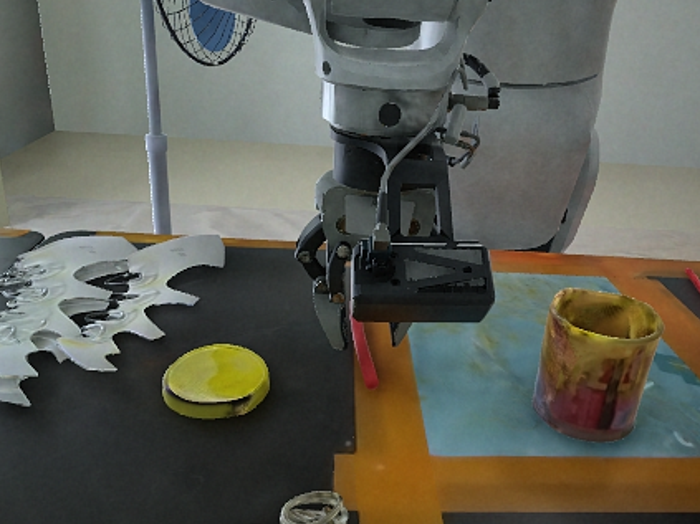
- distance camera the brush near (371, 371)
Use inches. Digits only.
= 16.7
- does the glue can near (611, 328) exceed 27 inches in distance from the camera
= no
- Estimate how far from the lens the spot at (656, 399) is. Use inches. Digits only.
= 16.8
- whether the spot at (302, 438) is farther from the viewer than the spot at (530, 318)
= no
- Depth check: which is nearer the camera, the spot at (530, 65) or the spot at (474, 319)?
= spot at (474, 319)
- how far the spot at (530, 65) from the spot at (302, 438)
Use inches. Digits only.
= 17.4
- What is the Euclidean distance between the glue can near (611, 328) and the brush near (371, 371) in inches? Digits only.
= 6.3
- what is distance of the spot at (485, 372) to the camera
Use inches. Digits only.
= 17.5
